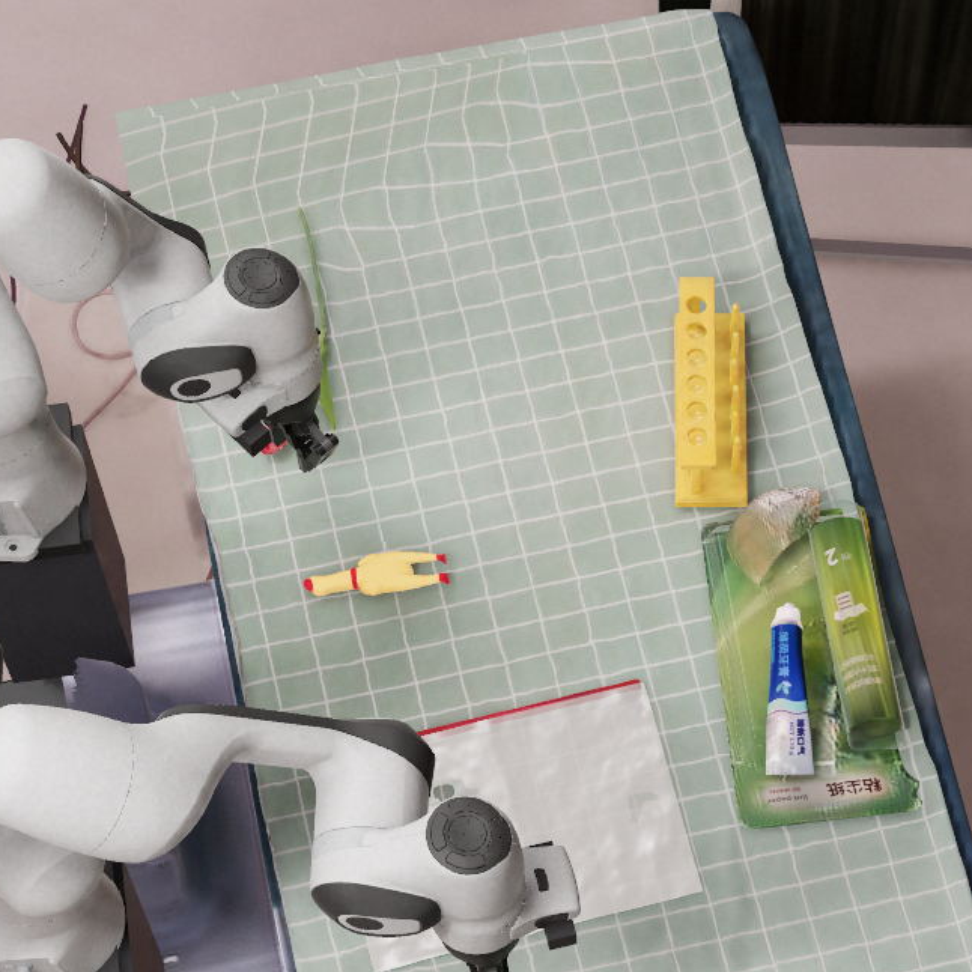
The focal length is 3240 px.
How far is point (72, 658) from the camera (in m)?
3.668
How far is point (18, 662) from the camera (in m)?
3.659
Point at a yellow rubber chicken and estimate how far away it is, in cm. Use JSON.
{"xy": [379, 571], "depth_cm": 336.2}
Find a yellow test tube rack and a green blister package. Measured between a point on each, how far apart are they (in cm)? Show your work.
Yellow test tube rack: pixel (706, 393), depth ≈ 336.9 cm
Green blister package: pixel (844, 664), depth ≈ 328.3 cm
Gap in the image plane ≈ 31.5 cm
Depth gap = 336.9 - 328.3 = 8.6 cm
Total distance = √(gap in the image plane² + depth gap²) = √(31.5² + 8.6²) = 32.7 cm
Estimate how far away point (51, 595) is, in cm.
351.9
